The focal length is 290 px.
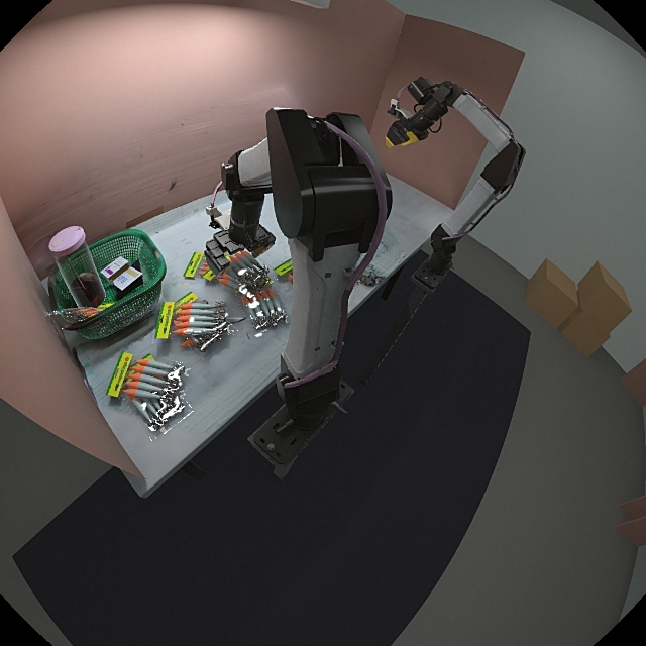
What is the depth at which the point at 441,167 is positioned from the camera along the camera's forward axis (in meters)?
1.180

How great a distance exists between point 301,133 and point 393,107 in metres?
0.672

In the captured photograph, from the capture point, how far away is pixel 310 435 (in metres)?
0.471

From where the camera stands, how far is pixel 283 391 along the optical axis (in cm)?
39.6

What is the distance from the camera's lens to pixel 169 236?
0.756 meters

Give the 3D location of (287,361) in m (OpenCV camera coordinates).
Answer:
(-0.048, 0.052, 0.385)

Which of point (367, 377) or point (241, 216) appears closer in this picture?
point (241, 216)

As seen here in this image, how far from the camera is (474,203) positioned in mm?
636

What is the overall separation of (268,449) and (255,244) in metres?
0.385

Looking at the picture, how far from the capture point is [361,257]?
849 mm

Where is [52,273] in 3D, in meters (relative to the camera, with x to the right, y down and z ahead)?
(-0.648, -0.120, 0.475)

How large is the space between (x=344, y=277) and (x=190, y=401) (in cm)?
38.9

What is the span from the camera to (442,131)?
42.04 inches

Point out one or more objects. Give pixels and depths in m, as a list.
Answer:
- green plastic basket (151,251): 0.589 m
- clear jar (79,283): 0.472 m
- bagged jig pack (200,322): 0.543 m

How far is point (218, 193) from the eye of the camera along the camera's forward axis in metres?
0.855

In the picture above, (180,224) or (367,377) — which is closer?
(180,224)

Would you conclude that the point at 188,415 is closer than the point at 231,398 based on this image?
Yes

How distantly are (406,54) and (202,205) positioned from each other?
3.865 ft
